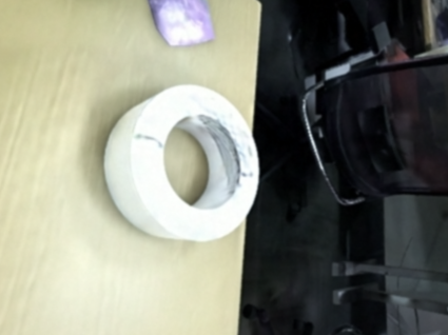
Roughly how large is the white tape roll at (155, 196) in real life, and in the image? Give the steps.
True span ~ 12.2 cm
Opposite edges: (181, 85), (181, 238)
Span in pixels = 238 - 85 = 153 px
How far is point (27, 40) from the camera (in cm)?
21.0
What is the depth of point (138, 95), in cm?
26.6
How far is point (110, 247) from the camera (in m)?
0.234
